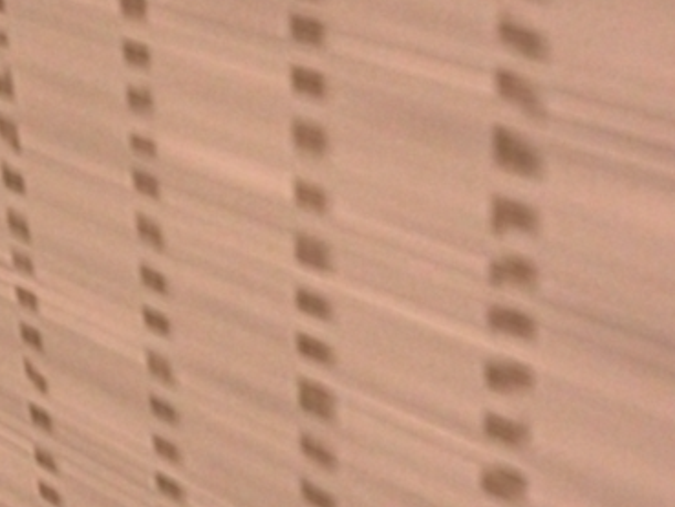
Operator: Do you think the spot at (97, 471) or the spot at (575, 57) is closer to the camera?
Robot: The spot at (575, 57) is closer.
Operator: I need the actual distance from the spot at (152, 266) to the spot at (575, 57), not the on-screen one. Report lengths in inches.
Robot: Roughly 7 in in a straight line.
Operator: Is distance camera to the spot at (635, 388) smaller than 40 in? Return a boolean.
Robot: True
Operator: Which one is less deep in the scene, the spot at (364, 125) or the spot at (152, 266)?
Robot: It looks like the spot at (364, 125) is nearer.
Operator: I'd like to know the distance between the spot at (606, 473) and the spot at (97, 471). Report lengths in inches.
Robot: I'd say 9 in.
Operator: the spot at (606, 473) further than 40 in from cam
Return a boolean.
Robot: False
